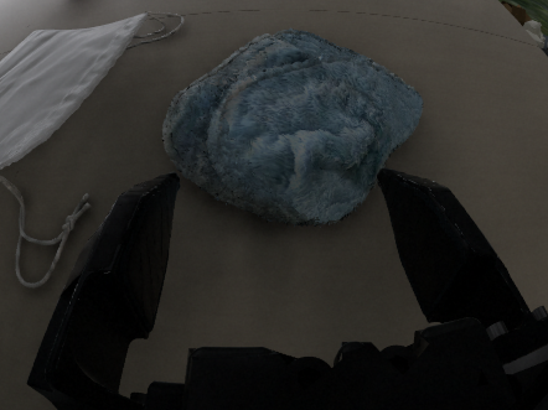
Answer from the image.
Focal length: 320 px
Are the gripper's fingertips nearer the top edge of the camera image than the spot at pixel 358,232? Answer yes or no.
Yes

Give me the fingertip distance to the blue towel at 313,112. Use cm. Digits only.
8.0

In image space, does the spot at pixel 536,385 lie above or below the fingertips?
Below

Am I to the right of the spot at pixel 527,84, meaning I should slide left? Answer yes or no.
No

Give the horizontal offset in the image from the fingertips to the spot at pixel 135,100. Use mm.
left 104

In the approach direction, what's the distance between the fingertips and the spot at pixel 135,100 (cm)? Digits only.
14.9

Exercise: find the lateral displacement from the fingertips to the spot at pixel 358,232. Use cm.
right 5.3

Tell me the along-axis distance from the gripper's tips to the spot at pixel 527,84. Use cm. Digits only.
15.9

